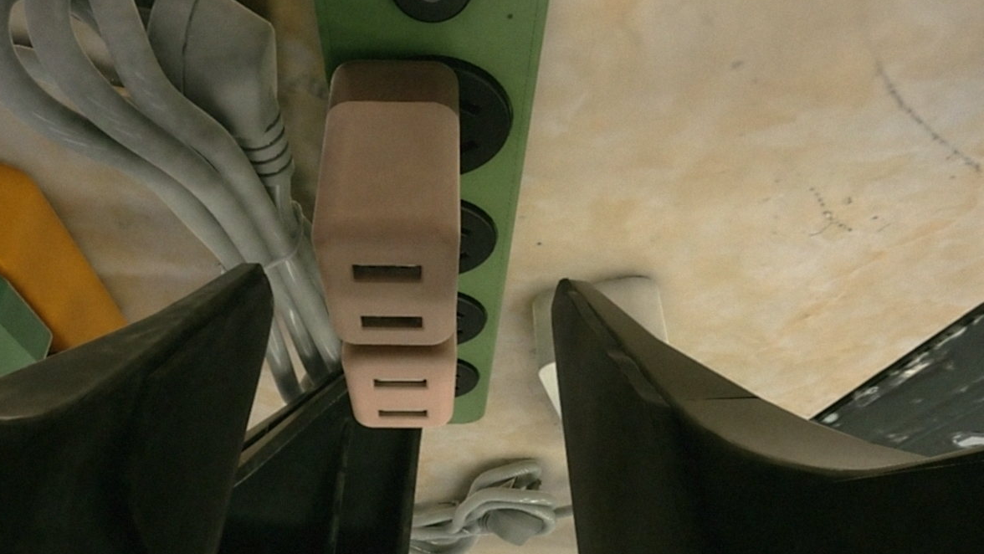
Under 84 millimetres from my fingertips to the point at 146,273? No.
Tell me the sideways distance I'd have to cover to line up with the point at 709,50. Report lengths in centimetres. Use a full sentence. With respect to the gripper tips, the lateral displacement of the point at 709,50 is 7.2 centimetres right.
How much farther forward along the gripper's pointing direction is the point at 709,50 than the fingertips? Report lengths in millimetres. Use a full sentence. Along where the gripper points, the separation between its tips and the point at 709,50 is 73 millimetres.
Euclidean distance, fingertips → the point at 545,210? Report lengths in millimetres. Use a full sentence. From the fingertips, the distance to the point at 545,210 comes to 108 millimetres.
